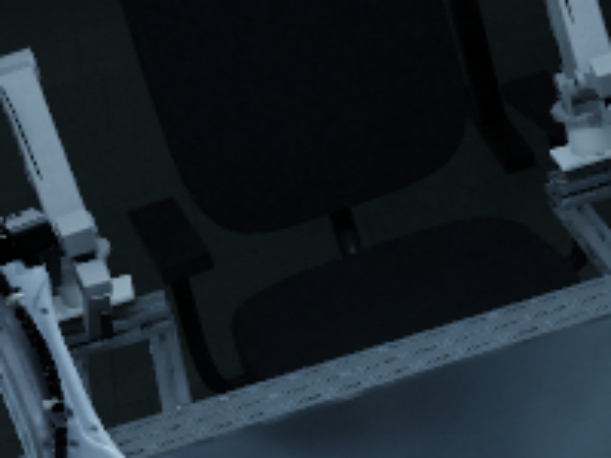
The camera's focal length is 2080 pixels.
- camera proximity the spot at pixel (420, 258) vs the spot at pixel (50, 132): The spot at pixel (50, 132)
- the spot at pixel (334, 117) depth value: 10.2 ft
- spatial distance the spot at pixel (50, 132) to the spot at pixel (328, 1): 3.1 ft
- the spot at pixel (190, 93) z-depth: 10.1 ft
